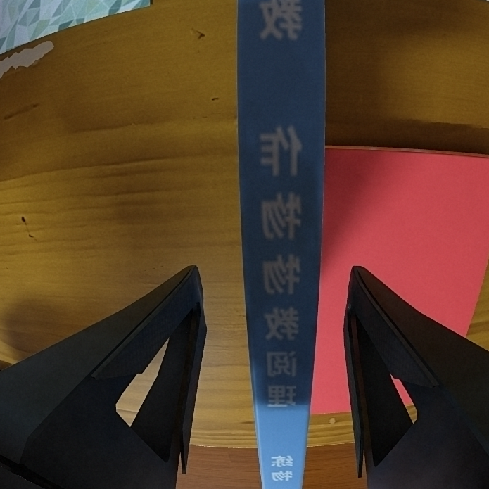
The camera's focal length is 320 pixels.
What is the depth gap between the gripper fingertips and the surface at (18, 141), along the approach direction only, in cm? approx. 13.4 centimeters
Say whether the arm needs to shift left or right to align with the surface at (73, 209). left
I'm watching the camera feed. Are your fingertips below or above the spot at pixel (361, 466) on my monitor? above
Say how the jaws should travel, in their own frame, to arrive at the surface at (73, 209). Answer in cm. left 16.8 centimeters, down 3.9 centimeters and forward 12.1 centimeters
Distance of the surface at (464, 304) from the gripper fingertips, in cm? approx. 20.6 centimeters
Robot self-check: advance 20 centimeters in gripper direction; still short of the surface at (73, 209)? no
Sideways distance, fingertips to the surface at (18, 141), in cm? left 22.4 centimeters
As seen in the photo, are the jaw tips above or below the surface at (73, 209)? below
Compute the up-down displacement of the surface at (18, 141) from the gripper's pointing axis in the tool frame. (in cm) up 2.1 centimeters
